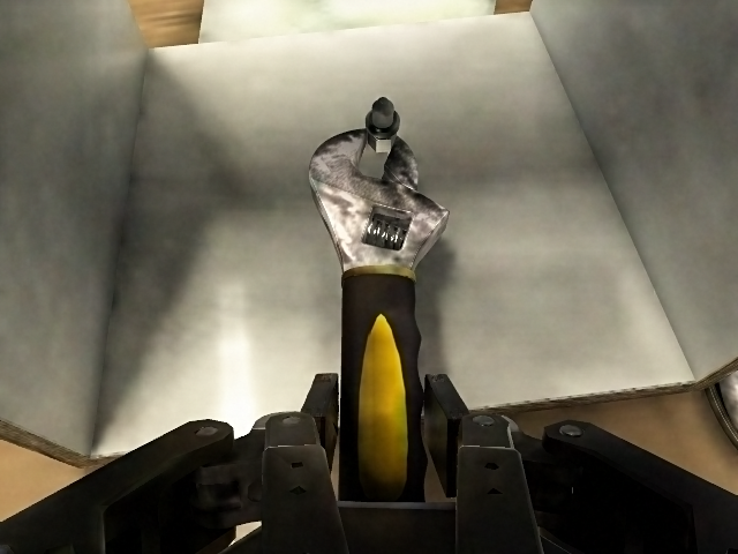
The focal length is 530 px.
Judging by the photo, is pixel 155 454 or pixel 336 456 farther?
pixel 336 456

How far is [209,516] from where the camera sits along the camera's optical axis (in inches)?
4.59

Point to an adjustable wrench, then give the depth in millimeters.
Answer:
[401,226], 197 millimeters

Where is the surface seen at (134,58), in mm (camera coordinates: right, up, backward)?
(-158, 147, -356)

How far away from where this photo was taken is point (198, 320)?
27.4cm

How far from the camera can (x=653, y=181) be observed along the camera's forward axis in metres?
0.267

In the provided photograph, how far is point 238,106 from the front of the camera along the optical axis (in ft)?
1.161

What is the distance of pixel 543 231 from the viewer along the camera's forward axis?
0.297m

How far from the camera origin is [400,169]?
0.681 ft

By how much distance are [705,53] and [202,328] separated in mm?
261

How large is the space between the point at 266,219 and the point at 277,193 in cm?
2.0

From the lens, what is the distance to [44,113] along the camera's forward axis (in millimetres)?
235

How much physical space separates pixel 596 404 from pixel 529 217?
107 millimetres

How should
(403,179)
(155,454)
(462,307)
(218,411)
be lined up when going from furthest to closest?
(462,307), (218,411), (403,179), (155,454)

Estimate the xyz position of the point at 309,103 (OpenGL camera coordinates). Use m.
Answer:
(-0.040, 0.116, -0.354)

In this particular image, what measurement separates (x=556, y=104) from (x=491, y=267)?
13.7cm

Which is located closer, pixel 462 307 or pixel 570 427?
pixel 570 427

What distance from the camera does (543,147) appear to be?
329 millimetres
